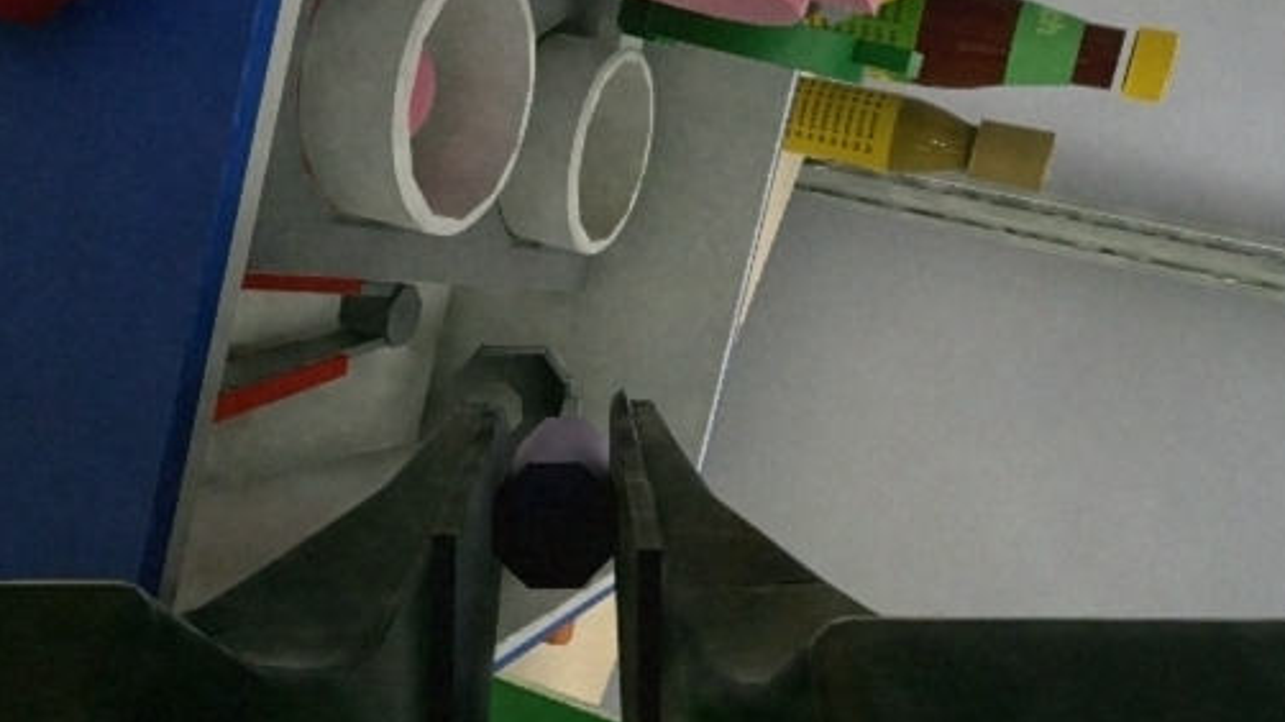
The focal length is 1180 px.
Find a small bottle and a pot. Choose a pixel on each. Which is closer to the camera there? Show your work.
Small bottle: at (840, 139), depth ≈ 59.6 cm
Pot: at (387, 32), depth ≈ 17.9 cm
Comparison: 17.9 < 59.6
Answer: pot
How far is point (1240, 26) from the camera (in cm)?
63.2
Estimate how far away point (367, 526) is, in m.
0.100
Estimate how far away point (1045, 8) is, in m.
0.518
